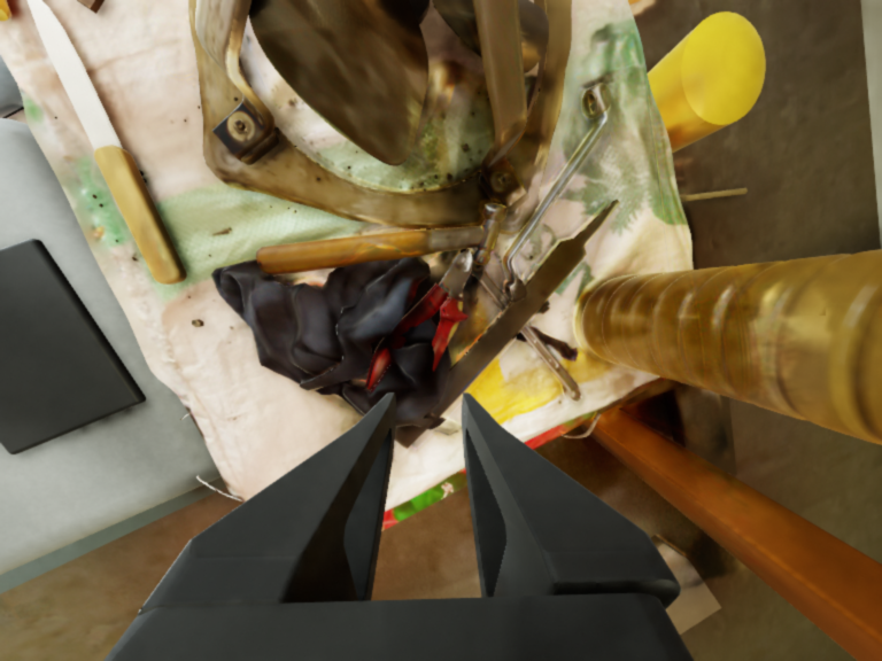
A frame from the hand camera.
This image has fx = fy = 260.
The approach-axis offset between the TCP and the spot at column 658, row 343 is 6.1 cm.
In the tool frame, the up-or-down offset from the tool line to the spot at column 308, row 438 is 11.5 cm down.
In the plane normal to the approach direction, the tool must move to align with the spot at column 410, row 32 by 1.1 cm to the left and 18.1 cm up.
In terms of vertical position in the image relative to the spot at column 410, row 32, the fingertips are further down.
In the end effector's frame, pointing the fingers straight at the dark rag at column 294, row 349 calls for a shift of 10.8 cm to the left and 2.5 cm down.
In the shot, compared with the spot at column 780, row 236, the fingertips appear lower.
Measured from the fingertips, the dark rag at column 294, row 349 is 14.5 cm away.
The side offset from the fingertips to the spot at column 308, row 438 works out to 11.4 cm to the left.
